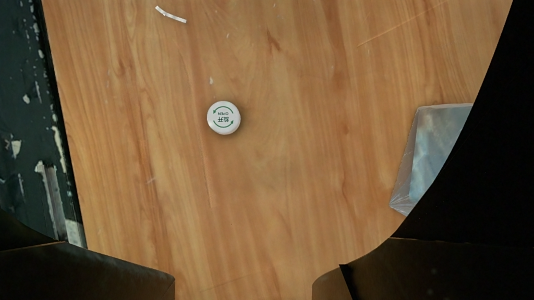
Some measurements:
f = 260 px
Determine if the end effector, advanced 10 cm along its pointing direction, would still be short of the white bottle cap at pixel (221, 115).
yes
Going 41 cm along the direction the fingers point: short of the spot at pixel (389, 188) still?
no
By how much, and which way, is the white bottle cap at pixel (221, 115) off to the side of the gripper, in centimetres?
3.2 cm to the left, roughly.
to point at the spot at pixel (320, 107) how must the gripper move in left right and up down
Give it in centimetres.
Move 6.3 cm to the right and 5.9 cm up.
Along the gripper's pointing direction, would the spot at pixel (367, 72) lie beyond a 40 cm advance?
no
Along the direction of approach, how far does the spot at pixel (320, 107) lie ahead of the tips, in centimetres?
17.5 cm more.
Identify whether the spot at pixel (367, 72) is left or right of the gripper in the image.
From what I can see, right.
